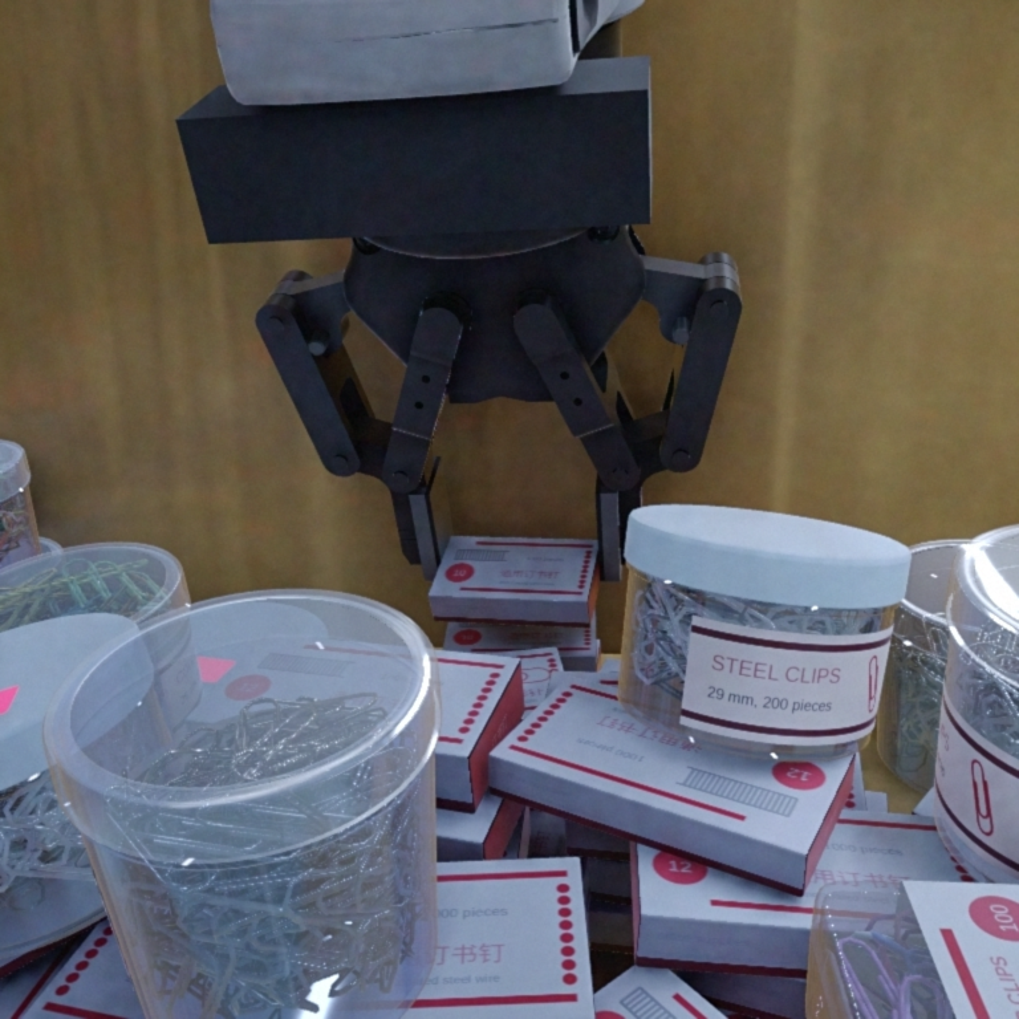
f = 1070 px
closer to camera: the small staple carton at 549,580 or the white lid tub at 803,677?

The white lid tub

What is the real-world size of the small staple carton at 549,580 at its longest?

Around 0.053 metres

